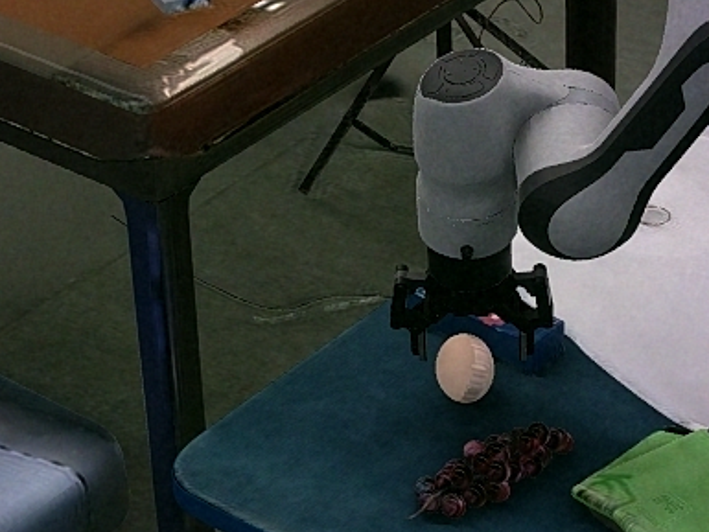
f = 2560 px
From the beige egg at (474,369) to point (218,477) it is 0.26 m.
Seen from the camera, the beige egg at (474,369) lies at a depth of 2.35 m.
Between point (708,205) and point (312,474), the one that comes first in depth is point (312,474).
